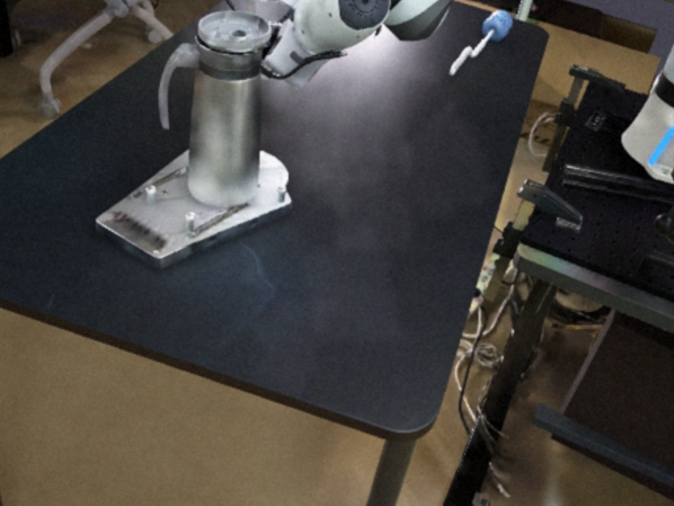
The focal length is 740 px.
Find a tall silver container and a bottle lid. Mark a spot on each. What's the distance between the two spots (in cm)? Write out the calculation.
Tall silver container: pixel (230, 91), depth: about 91.3 cm
Bottle lid: pixel (253, 34), depth: about 93.1 cm
Difference across the image: about 7.8 cm
Depth difference = 93.1 - 91.3 = 1.8 cm
Distance = sqrt(difference across the image^2 + depth difference^2) = sqrt(7.8^2 + 1.8^2) = 8.0 cm
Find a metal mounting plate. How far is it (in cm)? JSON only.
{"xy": [164, 202], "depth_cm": 100.4}
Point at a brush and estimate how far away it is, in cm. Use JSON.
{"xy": [502, 19], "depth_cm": 169.6}
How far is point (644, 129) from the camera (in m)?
1.199
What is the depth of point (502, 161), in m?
1.309
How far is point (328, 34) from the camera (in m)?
0.953
